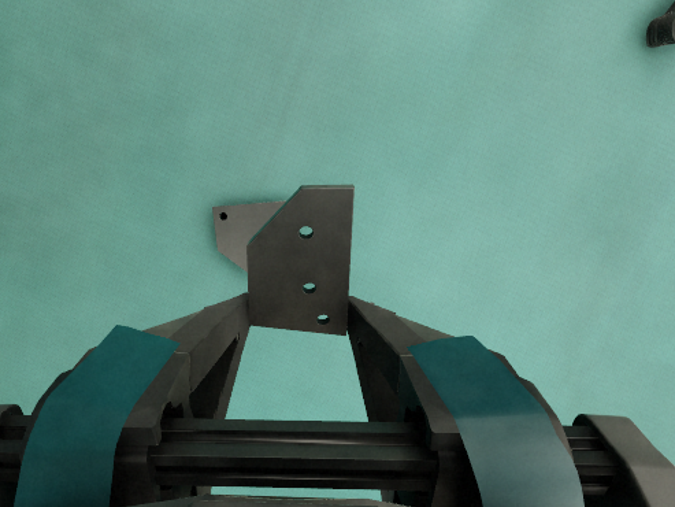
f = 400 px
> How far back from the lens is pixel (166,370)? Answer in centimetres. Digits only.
8.4
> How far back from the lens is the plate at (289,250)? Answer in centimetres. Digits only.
14.1
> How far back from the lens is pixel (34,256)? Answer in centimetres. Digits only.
24.6
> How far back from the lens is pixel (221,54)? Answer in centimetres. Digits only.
23.7
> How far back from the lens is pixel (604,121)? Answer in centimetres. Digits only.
26.4
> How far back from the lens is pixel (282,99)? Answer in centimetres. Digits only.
24.4
